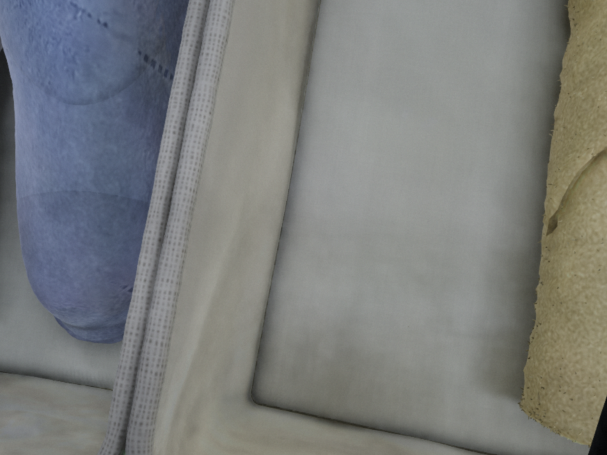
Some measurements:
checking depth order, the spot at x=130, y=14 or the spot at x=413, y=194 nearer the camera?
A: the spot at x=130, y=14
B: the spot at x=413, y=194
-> A
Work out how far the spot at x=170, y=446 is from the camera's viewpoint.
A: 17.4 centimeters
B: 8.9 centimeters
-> A
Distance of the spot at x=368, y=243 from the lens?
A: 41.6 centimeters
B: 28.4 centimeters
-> B
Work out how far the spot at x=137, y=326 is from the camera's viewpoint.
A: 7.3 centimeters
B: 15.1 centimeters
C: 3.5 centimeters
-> B
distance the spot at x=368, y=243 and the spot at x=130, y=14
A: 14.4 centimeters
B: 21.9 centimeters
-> A
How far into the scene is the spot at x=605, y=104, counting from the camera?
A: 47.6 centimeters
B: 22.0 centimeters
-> B
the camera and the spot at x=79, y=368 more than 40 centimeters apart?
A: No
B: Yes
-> A
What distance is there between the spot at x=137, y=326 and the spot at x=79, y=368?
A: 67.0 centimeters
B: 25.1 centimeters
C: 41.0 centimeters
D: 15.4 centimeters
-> D
